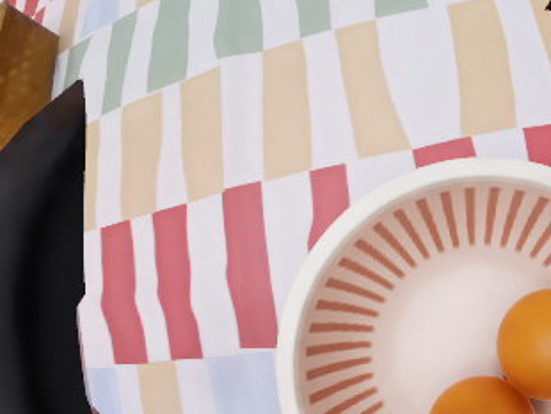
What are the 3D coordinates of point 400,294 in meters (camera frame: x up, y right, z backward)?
(-0.053, 0.075, -0.258)

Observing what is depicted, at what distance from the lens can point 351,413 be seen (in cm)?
22.9

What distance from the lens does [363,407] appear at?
237mm

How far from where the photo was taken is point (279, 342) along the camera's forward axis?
0.20 m

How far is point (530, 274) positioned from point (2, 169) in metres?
0.27

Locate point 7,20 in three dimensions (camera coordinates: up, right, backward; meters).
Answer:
(0.201, -0.298, -0.403)

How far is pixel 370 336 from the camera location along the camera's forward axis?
256 millimetres

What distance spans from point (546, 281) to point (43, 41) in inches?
21.30

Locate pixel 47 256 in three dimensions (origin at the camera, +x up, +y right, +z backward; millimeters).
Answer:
(-2, -10, -17)

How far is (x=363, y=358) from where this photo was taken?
0.25 m

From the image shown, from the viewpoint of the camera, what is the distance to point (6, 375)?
1.6cm

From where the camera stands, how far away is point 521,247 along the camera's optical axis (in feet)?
0.75

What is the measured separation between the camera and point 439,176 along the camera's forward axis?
0.19 m

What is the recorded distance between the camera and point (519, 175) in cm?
17.2
